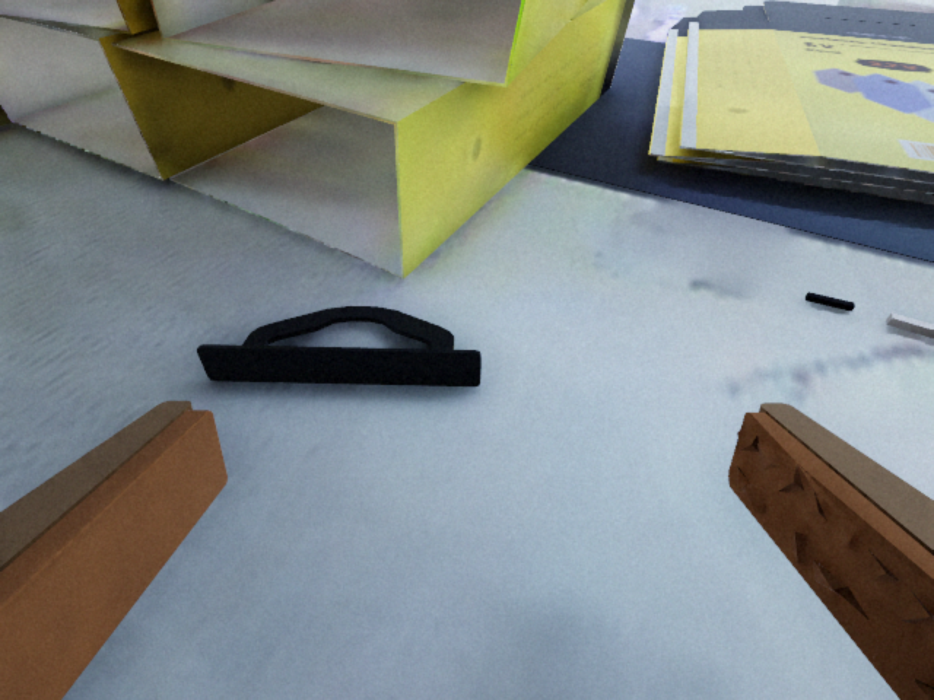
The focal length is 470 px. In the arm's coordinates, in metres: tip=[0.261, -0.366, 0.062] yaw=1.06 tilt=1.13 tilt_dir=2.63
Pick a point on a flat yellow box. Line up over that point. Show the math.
Flat yellow box: at (825, 60)
Where the gripper would land: (472, 525)
Offset right in the picture ≈ 0.170 m
Offset up in the picture ≈ 0.222 m
Picture right, in the arm's axes = (cos(yaw), sin(yaw)) = (cos(1.06), sin(1.06)) = (0.489, 0.872)
Picture up, in the arm's axes = (-sin(yaw), cos(yaw)) = (-0.872, 0.489)
Move = offset right * picture right + offset up * picture up = 0.170 * (0.489, 0.872) + 0.222 * (-0.872, 0.489) = (-0.110, 0.257) m
New position = tip + move = (0.261, -0.366) + (-0.110, 0.257) = (0.151, -0.109) m
Length of the move = sqrt((-0.110)^2 + 0.257^2) = 0.280 m
Already lined up (within 0.02 m)? 0.280 >= 0.02, so no
